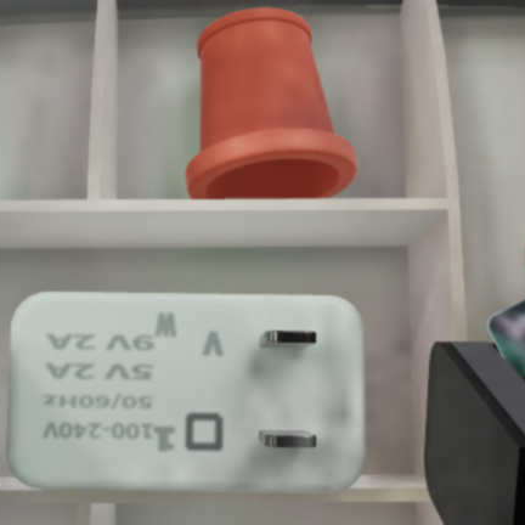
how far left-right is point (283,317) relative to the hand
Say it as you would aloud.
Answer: Right one centimetre
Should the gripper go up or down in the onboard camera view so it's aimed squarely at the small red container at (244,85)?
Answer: Up
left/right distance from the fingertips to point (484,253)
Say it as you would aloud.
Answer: Right five centimetres
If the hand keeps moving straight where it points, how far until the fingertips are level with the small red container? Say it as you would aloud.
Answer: Four centimetres
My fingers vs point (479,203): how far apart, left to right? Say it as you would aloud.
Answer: Right five centimetres
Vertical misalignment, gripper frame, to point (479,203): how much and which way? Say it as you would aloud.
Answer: Up two centimetres
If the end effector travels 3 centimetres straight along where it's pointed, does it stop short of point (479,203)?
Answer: Yes
